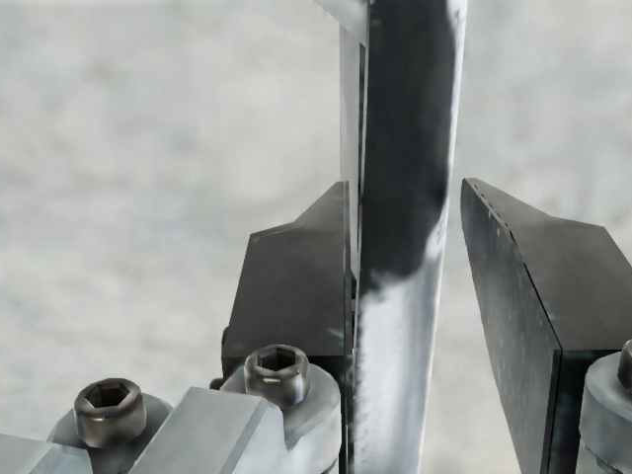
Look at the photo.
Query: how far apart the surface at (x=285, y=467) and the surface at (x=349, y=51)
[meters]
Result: 0.082 m
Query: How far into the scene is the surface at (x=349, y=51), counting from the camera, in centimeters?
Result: 12.6 cm
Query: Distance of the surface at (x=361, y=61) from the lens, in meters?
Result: 0.121 m
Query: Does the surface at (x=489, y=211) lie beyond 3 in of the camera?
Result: yes
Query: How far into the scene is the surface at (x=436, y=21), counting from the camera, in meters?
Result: 0.108 m
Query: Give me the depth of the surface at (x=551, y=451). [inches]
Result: 3.0 in
